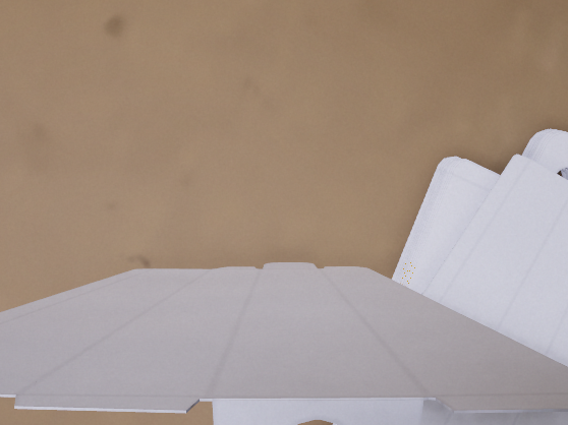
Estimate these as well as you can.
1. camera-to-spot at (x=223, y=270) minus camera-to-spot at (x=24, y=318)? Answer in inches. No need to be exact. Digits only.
4
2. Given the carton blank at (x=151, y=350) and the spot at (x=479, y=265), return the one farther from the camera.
spot at (x=479, y=265)
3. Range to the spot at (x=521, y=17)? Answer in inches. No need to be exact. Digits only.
16
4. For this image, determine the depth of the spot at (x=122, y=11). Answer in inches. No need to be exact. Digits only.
15
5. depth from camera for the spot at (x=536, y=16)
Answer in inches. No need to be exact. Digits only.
16
